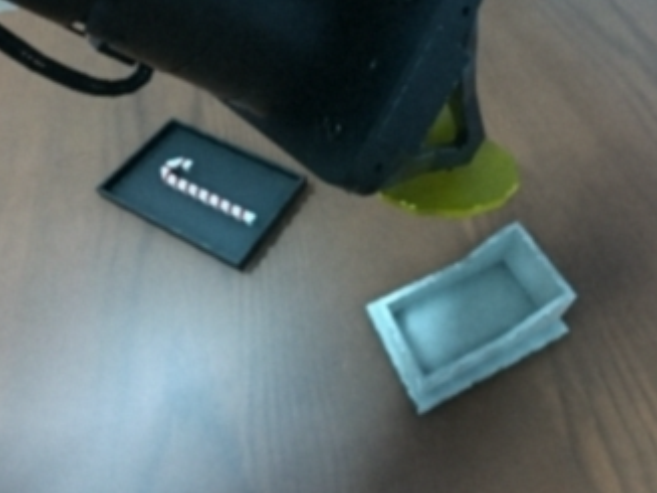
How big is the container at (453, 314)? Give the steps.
Physical span ≈ 11.6 cm
Edge pixels: (392, 360), (555, 269)
Span in pixels = √((555 - 392)² + (360 - 269)²) = 187 px
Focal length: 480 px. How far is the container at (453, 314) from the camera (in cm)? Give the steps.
Distance from the camera = focal length × physical span / span in pixels = 480 × 11.6 / 187 = 29.8 cm
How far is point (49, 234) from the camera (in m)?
0.37
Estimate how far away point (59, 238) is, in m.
0.37
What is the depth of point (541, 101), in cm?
44.6
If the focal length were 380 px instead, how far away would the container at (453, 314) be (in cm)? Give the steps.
Distance from the camera = focal length × physical span / span in pixels = 380 × 11.6 / 187 = 23.6 cm
